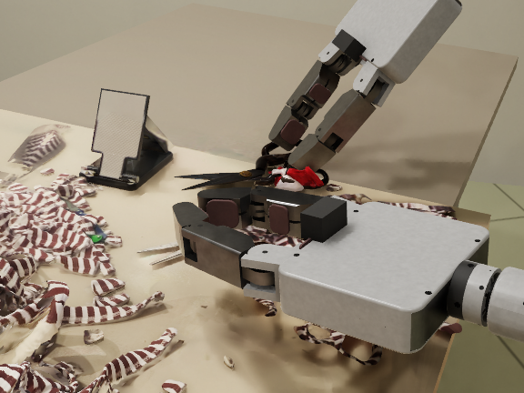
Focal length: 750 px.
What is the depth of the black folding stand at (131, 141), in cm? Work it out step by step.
Actual size ~ 12.1 cm
Edges: (120, 189), (144, 94)
Size in the image = sqrt((144 - 120)**2 + (189 - 94)**2) = 98 px
Distance = focal length * actual size / size in the image = 750 * 12.1 / 98 = 92.6 cm
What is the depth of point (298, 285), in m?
0.584
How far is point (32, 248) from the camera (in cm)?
78.9
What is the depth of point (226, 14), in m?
1.736
